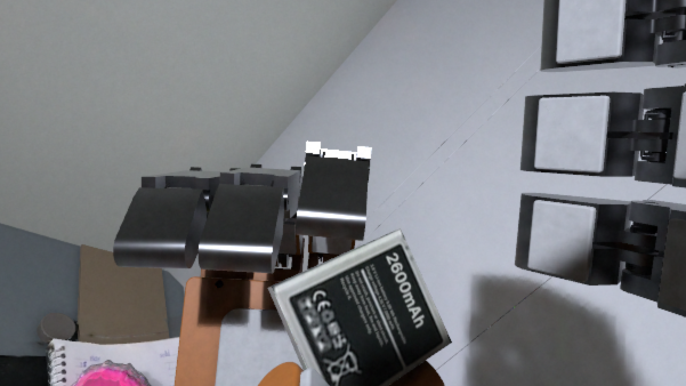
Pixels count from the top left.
Quick sanity check: the phone battery at (374, 289) more than 30 centimetres out from the camera? -> No
Quick sanity check: the small round tin at (53, 330) more than 20 centimetres out from the camera? -> Yes
Quick sanity check: the surface at (146, 209) more than 50 centimetres out from the camera? -> No
Quick sanity check: the surface at (144, 323) more than 20 centimetres out from the camera? -> Yes
